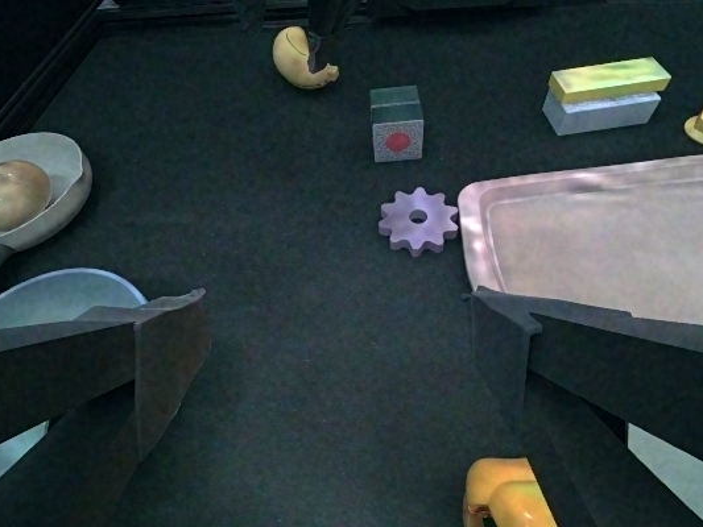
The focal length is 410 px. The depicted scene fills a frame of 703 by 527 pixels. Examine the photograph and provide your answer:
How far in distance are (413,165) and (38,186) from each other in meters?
0.287

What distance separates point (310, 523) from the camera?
7.69 inches

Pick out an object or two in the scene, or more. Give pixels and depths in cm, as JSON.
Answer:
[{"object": "green block", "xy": [404, 132], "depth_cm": 30.4}, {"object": "toy gear", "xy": [406, 236], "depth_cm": 27.3}]

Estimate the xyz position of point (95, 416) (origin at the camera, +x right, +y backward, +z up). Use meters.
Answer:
(-0.041, -0.065, -0.024)

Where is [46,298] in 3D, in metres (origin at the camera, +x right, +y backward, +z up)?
(-0.179, -0.238, -0.021)

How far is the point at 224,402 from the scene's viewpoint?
0.231 meters

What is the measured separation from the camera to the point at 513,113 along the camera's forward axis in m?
0.346

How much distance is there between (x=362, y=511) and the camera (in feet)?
0.644

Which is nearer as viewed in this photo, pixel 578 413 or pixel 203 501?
pixel 578 413

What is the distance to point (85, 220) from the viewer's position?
12.69 inches

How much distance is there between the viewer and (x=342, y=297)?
0.263 m

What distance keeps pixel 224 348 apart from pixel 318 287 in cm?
6.9

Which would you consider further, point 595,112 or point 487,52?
point 487,52

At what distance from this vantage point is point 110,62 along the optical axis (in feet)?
1.504

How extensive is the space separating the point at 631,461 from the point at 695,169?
1.025ft

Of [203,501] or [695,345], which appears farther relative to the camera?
[203,501]

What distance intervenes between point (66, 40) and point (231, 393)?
0.471 metres

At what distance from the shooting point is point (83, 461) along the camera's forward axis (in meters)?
0.058
